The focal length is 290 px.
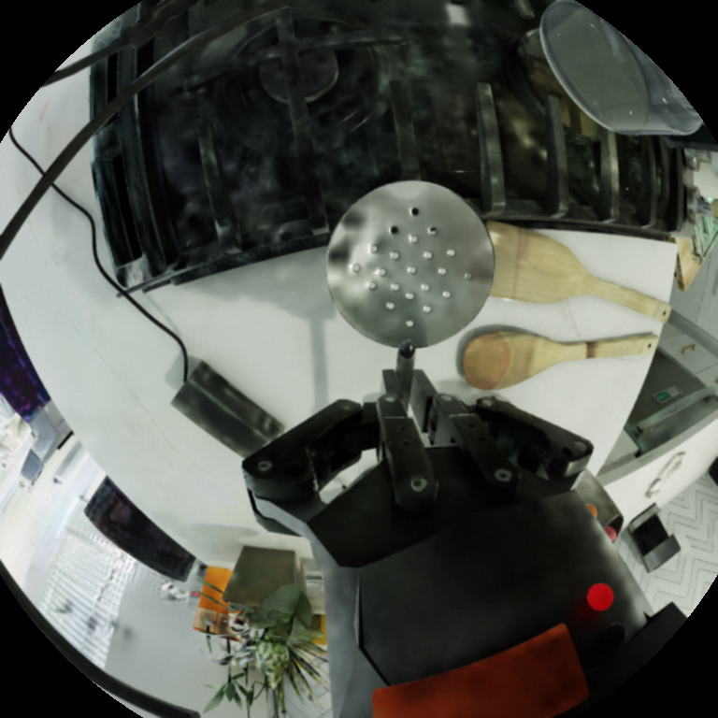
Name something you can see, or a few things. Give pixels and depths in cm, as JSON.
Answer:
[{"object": "black power adapter", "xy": [233, 418], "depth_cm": 24.3}, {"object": "thin cable", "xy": [103, 273], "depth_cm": 16.1}, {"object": "potted plant", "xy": [271, 588], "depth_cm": 38.9}, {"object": "wooden utensil", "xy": [508, 358], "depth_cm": 24.1}, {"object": "steel skimmer", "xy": [354, 243], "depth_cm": 12.8}, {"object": "black stovetop", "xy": [230, 241], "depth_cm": 16.6}]

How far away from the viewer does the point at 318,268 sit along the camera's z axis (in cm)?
20.9

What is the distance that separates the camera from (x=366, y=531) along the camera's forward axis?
0.063m

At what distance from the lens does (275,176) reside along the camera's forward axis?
0.187 metres

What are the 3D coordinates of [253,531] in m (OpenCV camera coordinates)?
(-0.189, 0.310, 0.432)

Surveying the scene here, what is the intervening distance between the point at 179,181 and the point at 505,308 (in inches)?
11.33

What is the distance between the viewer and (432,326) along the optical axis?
0.151 metres

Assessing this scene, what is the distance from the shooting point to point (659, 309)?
0.211 m

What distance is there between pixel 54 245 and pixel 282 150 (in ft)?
0.917

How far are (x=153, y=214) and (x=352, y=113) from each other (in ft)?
0.522

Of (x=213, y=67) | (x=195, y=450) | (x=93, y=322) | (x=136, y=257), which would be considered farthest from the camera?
(x=195, y=450)

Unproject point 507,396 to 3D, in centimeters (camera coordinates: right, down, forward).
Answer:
(15.7, 4.0, 27.6)

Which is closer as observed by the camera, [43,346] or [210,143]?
[210,143]

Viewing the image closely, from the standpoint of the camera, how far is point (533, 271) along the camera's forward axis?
0.656 ft

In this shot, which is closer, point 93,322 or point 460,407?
point 460,407

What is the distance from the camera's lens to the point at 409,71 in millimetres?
142

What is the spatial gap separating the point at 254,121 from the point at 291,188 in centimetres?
6.5

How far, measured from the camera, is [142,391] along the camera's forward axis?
0.269m
